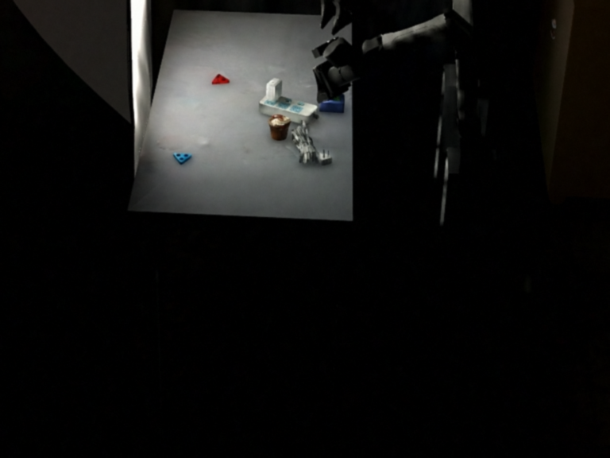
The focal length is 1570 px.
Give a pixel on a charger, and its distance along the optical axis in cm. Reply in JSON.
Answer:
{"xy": [274, 90], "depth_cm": 462.4}

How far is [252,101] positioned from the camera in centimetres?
472.4

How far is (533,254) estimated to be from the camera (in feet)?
16.396

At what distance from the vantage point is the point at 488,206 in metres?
4.486

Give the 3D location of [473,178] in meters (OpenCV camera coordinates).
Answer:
(0.475, -0.142, 4.411)

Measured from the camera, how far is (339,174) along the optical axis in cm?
440.5

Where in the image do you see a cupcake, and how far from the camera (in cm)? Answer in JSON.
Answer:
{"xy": [279, 125], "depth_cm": 451.1}

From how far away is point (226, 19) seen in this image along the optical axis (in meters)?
5.156

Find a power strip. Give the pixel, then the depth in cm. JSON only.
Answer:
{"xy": [295, 113], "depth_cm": 461.3}

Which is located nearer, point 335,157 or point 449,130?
point 335,157

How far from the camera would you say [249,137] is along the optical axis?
4551 mm

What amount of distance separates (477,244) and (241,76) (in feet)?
2.992

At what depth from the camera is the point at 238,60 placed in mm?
4928

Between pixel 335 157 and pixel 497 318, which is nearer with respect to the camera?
pixel 335 157

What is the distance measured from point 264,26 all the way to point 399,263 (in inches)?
35.43

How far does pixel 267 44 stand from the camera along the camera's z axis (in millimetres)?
5024

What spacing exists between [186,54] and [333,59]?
831mm

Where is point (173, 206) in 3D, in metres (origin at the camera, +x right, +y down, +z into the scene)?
(-0.356, -0.061, 4.251)

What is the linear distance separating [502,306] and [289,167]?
2.817ft

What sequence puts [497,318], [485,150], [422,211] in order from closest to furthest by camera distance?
[485,150]
[497,318]
[422,211]
